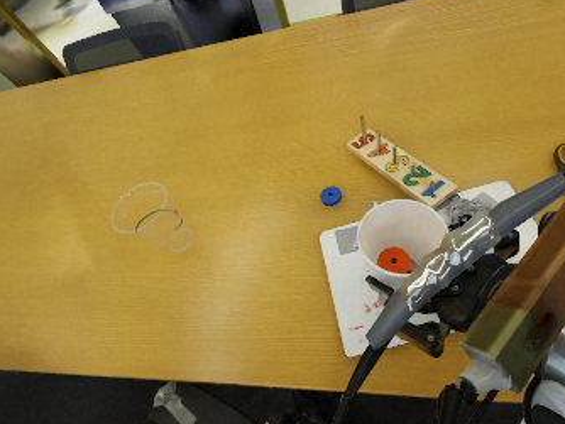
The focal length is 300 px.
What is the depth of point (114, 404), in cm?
151.2
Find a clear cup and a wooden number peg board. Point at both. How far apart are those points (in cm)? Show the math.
Clear cup: pixel (156, 227), depth ~ 46.7 cm
Wooden number peg board: pixel (432, 190), depth ~ 45.9 cm
Offset in the image plane ~ 42.6 cm
Depth offset = 46.7 - 45.9 = 0.8 cm
Straight-line distance = sqrt(offset in the image plane**2 + depth offset**2) = sqrt(42.6**2 + 0.8**2) = 42.6 cm
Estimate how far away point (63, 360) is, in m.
0.501
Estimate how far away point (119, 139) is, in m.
0.770
